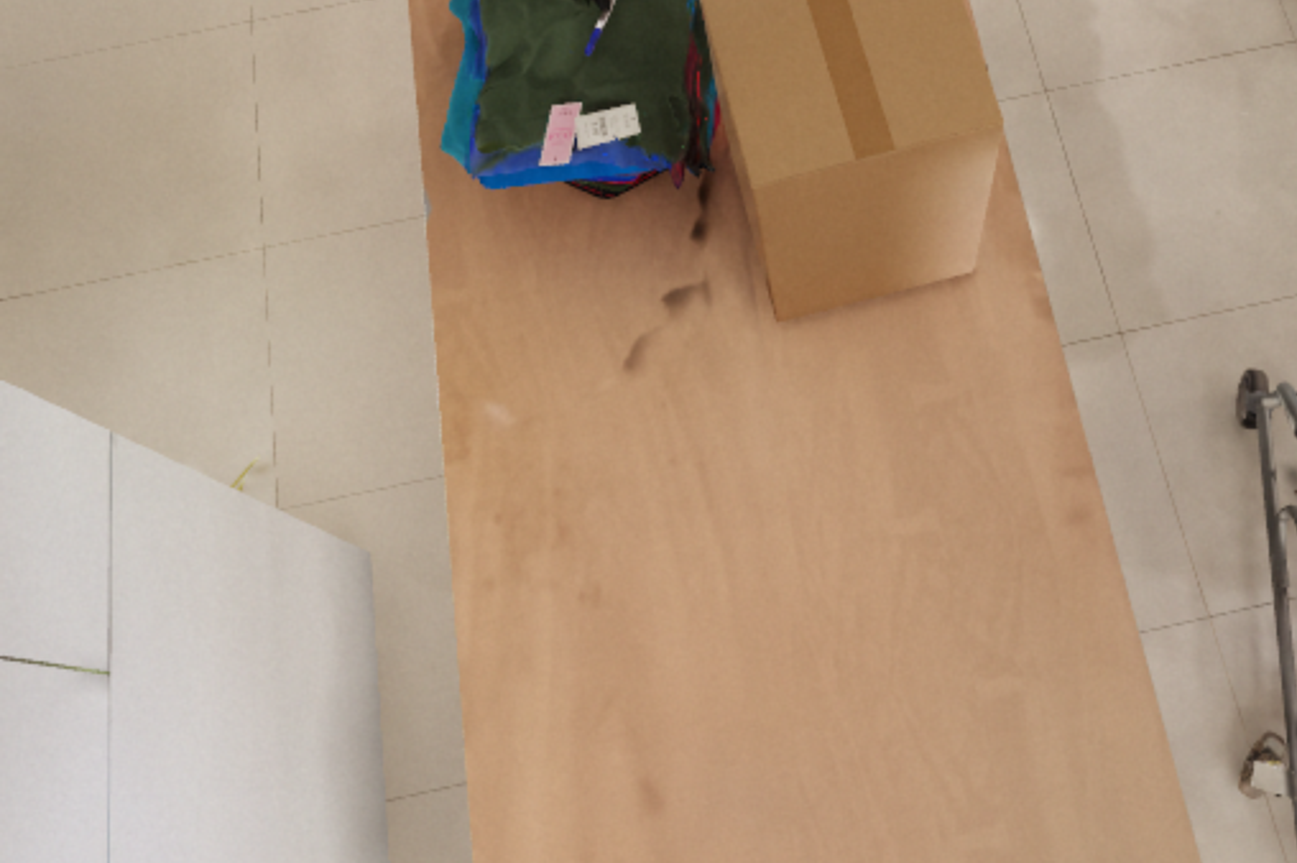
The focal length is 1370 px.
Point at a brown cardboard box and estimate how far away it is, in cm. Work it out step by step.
Pixel: (846, 113)
Edge pixels: (730, 148), (990, 79)
Apparent size = √((990 - 730)² + (148 - 79)²) = 269 px
Real size ≈ 33.2 cm
Distance from the camera = focal length · real size / apparent size = 1370 · 33.2 / 269 = 169.1 cm
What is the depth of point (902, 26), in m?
1.732
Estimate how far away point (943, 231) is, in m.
1.961
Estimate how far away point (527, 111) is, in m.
2.097
